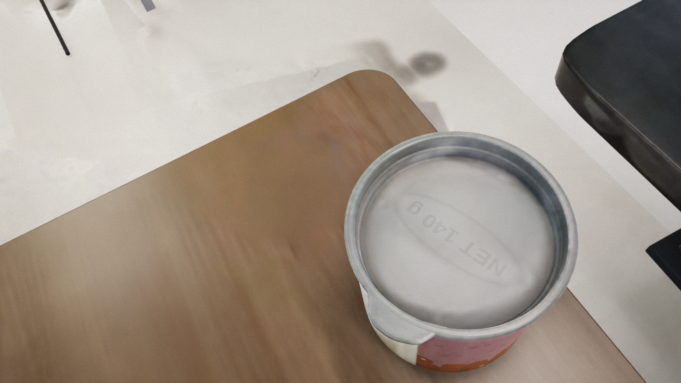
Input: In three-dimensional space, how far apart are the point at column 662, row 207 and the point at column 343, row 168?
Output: 949mm
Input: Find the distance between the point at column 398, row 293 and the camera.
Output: 151mm
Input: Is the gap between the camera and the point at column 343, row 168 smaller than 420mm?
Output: Yes
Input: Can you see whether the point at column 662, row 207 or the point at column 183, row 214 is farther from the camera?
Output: The point at column 662, row 207
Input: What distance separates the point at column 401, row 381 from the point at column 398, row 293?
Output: 50mm
